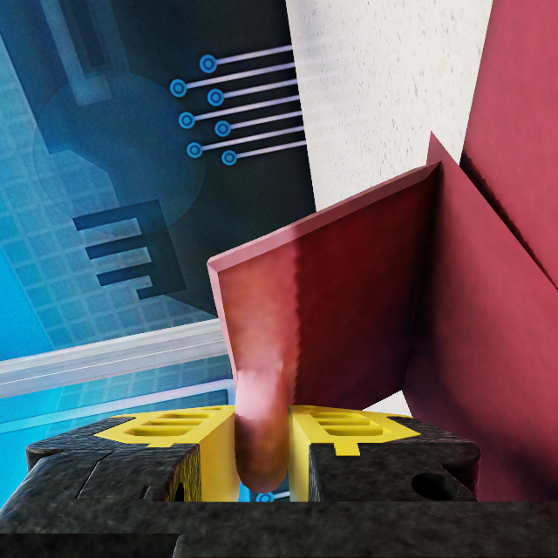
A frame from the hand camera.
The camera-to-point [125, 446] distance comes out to 8 cm.
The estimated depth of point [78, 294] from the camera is 73 cm.
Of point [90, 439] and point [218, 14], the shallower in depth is point [90, 439].
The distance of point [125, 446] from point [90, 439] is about 1 cm.
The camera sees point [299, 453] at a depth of 10 cm.
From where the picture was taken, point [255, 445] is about 12 cm away.
